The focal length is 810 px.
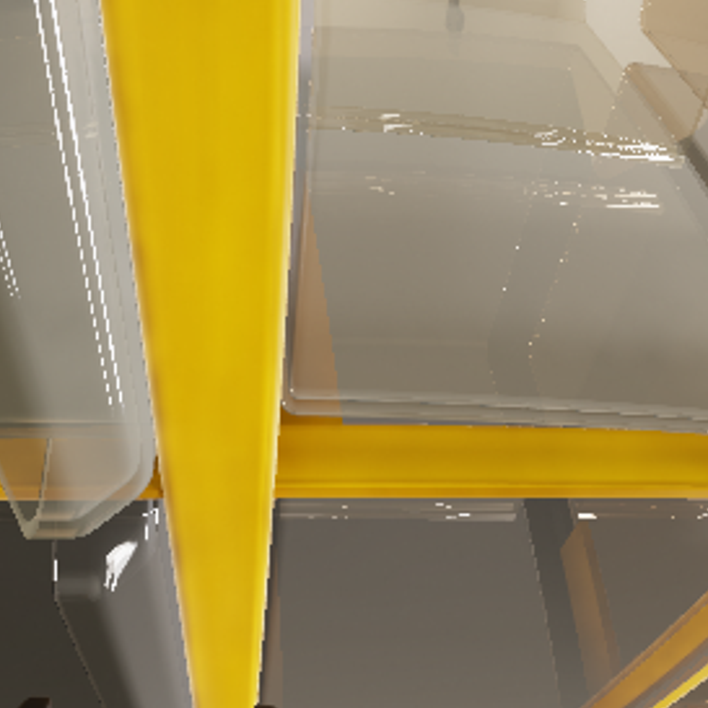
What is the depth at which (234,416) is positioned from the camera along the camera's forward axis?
75 mm

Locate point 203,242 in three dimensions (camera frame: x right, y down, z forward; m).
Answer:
(-0.011, -0.008, 0.060)

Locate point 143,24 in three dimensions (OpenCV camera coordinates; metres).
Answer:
(-0.012, -0.021, 0.046)

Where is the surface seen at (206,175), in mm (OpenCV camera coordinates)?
(-10, -13, 55)

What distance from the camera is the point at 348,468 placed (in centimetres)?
9.0

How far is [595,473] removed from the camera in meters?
0.095

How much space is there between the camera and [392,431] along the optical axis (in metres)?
0.095

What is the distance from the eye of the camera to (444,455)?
0.093 meters

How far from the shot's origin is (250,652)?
0.118 meters

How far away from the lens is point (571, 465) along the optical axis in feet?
0.311

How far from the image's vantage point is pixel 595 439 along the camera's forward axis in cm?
9.8

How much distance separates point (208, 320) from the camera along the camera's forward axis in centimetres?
6.6
